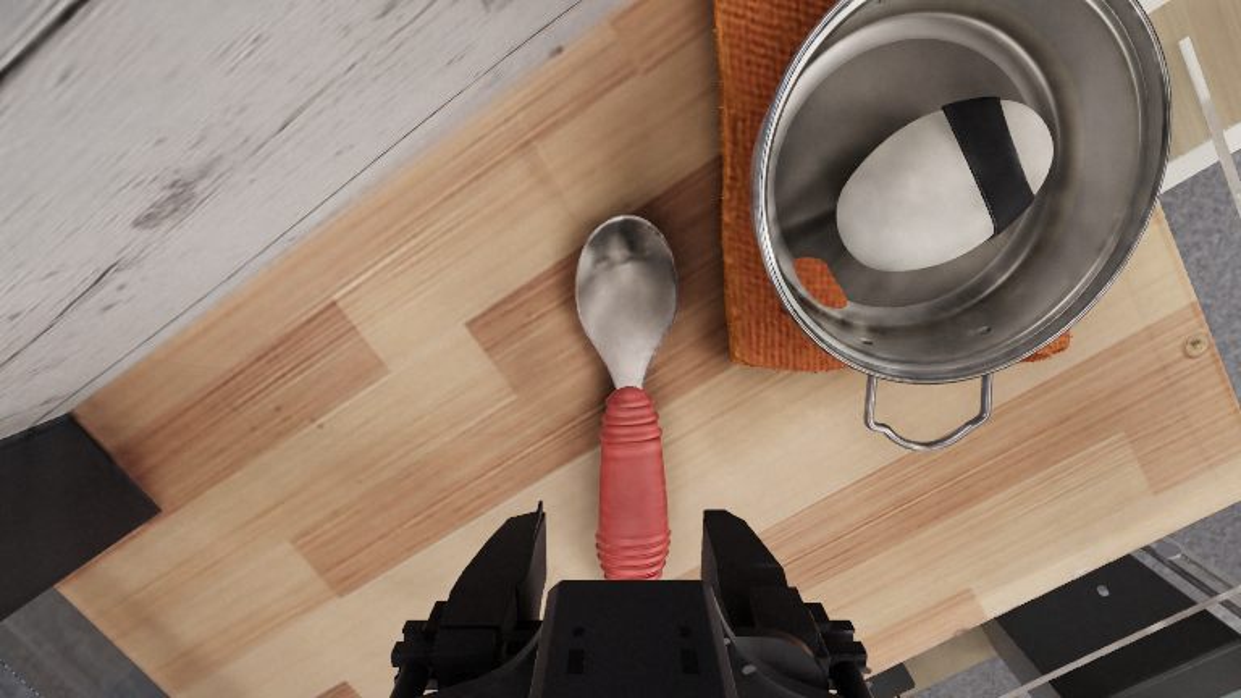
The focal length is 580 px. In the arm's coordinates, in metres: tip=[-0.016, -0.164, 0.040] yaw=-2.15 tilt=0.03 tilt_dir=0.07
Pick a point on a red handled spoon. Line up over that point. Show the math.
Red handled spoon: pixel (631, 504)
Where the gripper would land: (628, 504)
Offset right in the image ~ 0.001 m
Offset up in the image ~ 0.001 m
Image right, in the arm's axes = (cos(yaw), sin(yaw)) = (cos(-2.15), sin(-2.15)) = (-0.547, -0.837)
Image up, in the arm's axes = (-sin(yaw), cos(yaw)) = (0.837, -0.547)
Move = offset right * image right + offset up * image up = 0.001 * (-0.547, -0.837) + 0.001 * (0.837, -0.547) = (0.000, -0.001) m
Target = tip + move = (-0.016, -0.164) + (0.000, -0.001) = (-0.016, -0.165) m
Distance to move = sqrt(0.000**2 + (-0.001)**2) = 0.001 m
Lined up before the move (within 0.02 m)? 0.001 < 0.02, so yes
